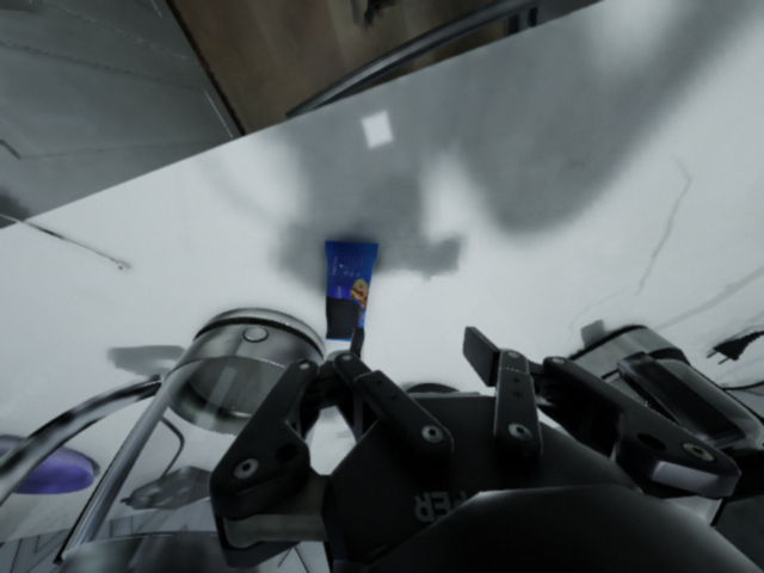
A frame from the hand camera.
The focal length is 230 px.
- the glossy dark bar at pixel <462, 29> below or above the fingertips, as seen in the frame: above
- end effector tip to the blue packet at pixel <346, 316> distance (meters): 0.111
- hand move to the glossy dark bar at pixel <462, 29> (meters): right: 0.058, up: 0.256, forward: 0.110
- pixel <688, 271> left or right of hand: right
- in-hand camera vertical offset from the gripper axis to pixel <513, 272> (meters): up: 0.027
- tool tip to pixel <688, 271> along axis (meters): 0.104
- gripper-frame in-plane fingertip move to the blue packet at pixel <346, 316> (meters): left: 0.057, down: 0.021
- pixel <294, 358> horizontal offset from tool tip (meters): left: 0.108
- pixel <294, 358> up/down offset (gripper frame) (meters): down: 0.052
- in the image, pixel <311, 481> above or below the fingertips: below
